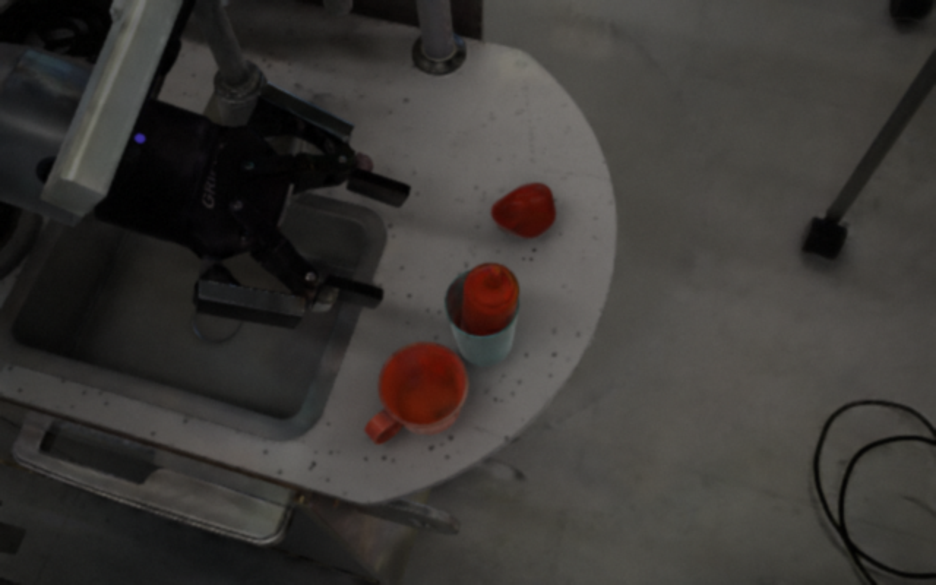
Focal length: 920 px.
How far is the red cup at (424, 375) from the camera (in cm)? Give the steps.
True size: about 6.0 cm
Edges: (410, 431), (434, 342)
Size in pixels = sqrt((434 - 410)^2 + (431 - 342)^2) = 92 px
Depth = focal length * true size / size in pixels = 920 * 6.0 / 92 = 60.0 cm
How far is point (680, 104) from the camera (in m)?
1.394
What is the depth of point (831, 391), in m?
1.198
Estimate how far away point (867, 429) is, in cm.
117.5
